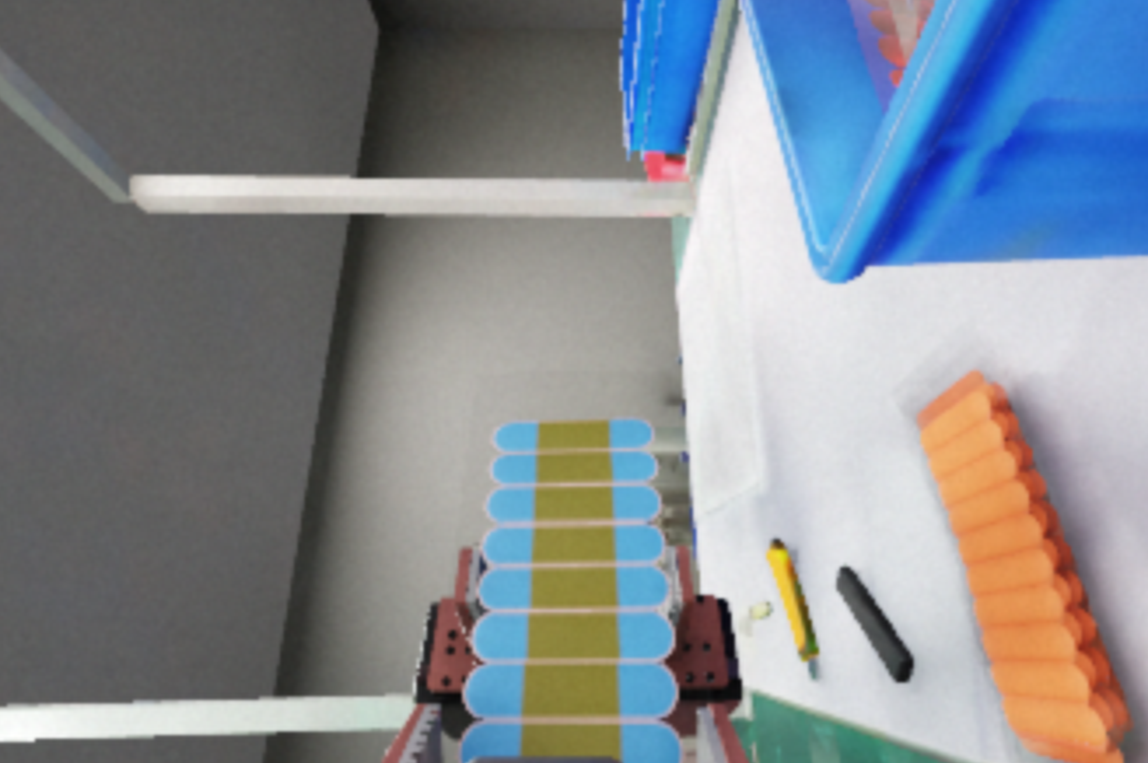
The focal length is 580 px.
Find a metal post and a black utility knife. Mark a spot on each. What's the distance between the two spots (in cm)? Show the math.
Metal post: at (68, 715), depth ~ 83.2 cm
Black utility knife: at (876, 621), depth ~ 42.8 cm
Gap across the image ~ 100.6 cm
Depth gap = 83.2 - 42.8 = 40.4 cm
Distance = sqrt(gap across the image**2 + depth gap**2) = sqrt(100.6**2 + 40.4**2) = 108.4 cm
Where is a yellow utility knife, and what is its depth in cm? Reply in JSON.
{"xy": [792, 596], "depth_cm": 59.7}
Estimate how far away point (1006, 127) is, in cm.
14.1
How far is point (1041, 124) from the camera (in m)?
0.145
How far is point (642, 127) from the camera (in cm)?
107.6
